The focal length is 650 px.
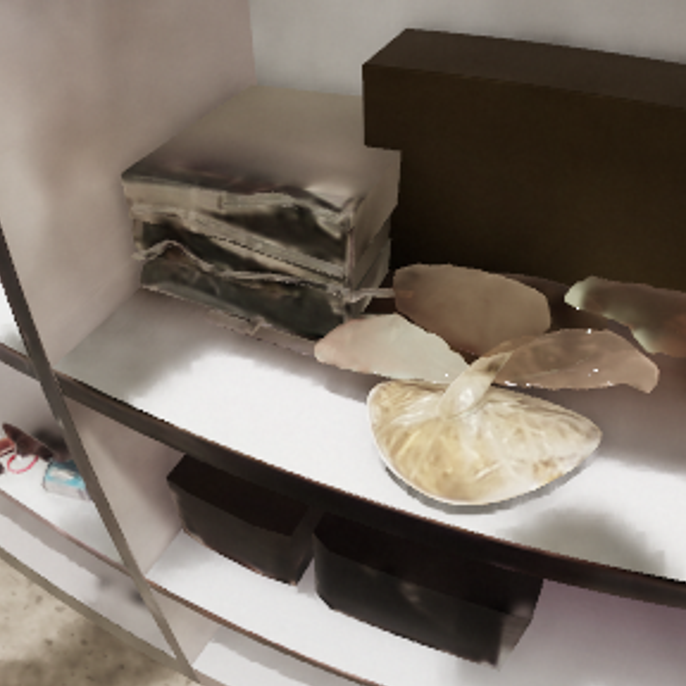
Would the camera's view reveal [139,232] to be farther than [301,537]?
No

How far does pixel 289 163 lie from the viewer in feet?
1.47

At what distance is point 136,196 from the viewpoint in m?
0.45

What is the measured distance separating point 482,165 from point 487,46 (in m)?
0.10

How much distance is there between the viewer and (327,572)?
593 millimetres

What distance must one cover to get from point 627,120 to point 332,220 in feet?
0.66

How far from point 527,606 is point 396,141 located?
0.39m

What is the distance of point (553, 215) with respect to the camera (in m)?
0.44

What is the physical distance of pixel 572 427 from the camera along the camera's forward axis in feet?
1.19

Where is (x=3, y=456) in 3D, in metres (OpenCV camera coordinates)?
(-0.436, 0.169, 0.773)

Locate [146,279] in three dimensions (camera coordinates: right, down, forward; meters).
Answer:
(-0.160, -0.049, 0.511)

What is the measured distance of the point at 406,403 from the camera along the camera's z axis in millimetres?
372

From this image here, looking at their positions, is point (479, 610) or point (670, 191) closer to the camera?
point (670, 191)

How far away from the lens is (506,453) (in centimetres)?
34.5

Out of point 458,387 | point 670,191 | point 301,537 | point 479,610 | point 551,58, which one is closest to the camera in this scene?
point 458,387

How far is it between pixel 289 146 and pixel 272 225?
87 millimetres

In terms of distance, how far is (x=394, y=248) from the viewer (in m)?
0.51
